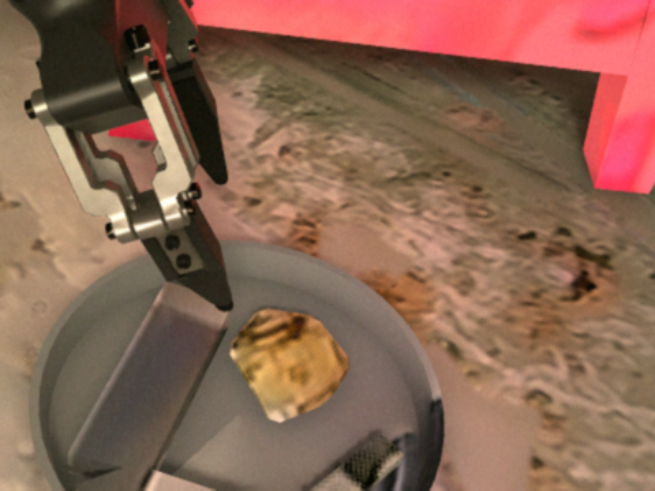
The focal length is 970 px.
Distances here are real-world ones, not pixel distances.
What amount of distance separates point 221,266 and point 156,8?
0.301 feet

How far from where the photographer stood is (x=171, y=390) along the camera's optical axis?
16.13 inches

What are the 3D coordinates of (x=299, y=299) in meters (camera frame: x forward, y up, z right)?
(0.475, -0.026, -0.014)

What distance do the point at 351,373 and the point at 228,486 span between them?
0.083 metres

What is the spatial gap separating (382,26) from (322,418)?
0.655 ft

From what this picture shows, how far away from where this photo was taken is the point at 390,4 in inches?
19.03

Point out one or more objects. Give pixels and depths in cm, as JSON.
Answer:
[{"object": "yellow scrap", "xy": [268, 355], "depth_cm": 43.8}]

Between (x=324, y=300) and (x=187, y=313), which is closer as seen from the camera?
(x=187, y=313)

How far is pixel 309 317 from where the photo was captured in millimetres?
453

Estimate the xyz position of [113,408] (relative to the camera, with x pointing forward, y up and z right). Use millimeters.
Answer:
(399, -68, -89)

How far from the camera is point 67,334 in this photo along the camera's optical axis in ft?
1.396

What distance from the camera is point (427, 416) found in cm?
42.7

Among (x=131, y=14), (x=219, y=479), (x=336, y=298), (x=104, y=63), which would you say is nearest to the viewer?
(x=104, y=63)

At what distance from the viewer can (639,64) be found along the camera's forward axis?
511 mm

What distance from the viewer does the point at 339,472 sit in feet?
1.324

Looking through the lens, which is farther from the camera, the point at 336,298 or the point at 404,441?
the point at 336,298

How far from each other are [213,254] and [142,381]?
0.349 feet

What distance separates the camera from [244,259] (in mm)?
473
